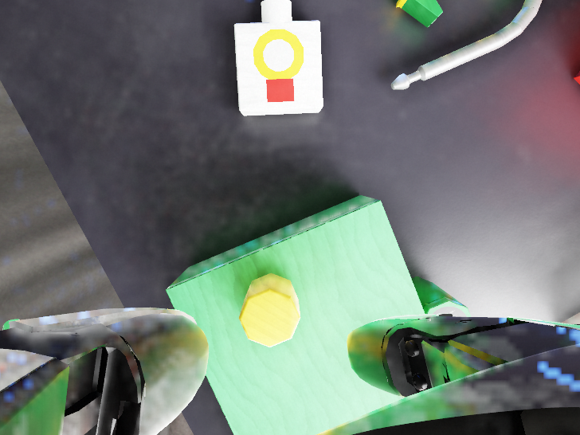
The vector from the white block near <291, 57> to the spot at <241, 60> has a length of 0.020 meters.
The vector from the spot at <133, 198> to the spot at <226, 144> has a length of 0.048 meters.
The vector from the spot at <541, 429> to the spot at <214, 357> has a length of 0.128 meters.
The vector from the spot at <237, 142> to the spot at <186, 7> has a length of 0.060 meters.
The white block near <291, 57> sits 0.147 meters from the camera.
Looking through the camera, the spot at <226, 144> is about 0.162 meters away.
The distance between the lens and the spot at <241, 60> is 0.146 meters.
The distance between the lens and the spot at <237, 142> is 0.162 meters.
